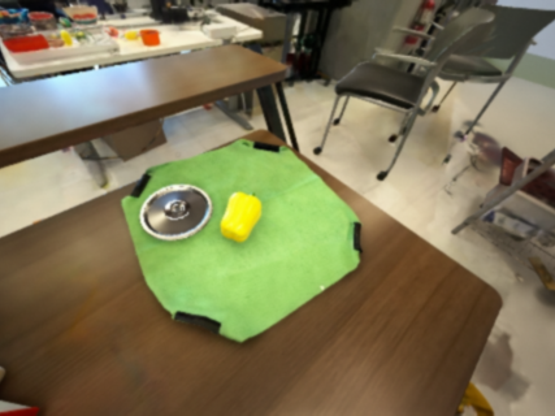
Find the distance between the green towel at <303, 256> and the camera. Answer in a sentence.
Along the camera's viewing axis, the green towel at <303, 256> is 28.4 cm out.
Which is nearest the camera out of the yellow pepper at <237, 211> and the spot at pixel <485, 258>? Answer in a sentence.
When the yellow pepper at <237, 211> and the spot at pixel <485, 258> are compared by distance to the camera, the closer is the yellow pepper at <237, 211>.
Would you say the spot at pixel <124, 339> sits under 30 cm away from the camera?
yes
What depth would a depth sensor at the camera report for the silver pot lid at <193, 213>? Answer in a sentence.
The estimated depth of the silver pot lid at <193, 213> from the camera is 29.5 cm.
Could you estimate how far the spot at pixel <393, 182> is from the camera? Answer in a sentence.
The picture puts the spot at pixel <393, 182> at a depth of 152.3 cm.
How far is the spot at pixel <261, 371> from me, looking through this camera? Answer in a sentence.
The estimated depth of the spot at pixel <261, 371> from the camera is 20.6 cm.
